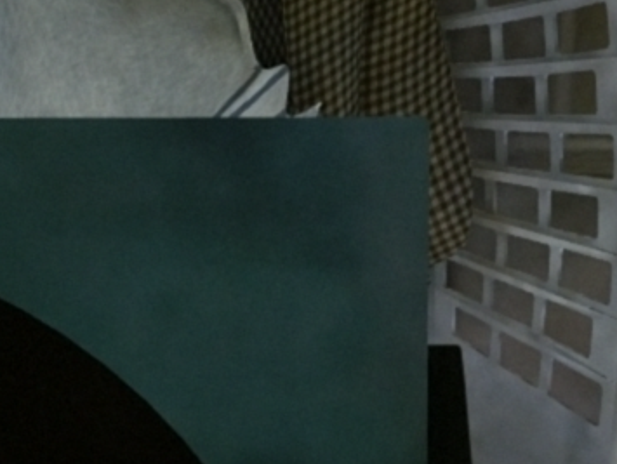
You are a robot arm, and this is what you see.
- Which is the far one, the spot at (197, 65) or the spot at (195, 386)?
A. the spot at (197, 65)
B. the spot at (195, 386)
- A
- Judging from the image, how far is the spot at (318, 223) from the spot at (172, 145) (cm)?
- 1.9 centimeters
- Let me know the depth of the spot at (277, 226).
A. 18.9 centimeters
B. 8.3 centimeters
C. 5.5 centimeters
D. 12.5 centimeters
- D
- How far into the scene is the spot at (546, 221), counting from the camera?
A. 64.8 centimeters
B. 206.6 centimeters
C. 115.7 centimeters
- A
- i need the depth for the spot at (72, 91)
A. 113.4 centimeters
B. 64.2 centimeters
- B
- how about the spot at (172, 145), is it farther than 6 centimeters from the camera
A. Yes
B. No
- A
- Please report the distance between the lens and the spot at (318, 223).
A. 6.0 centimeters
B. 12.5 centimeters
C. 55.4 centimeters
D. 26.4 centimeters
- B
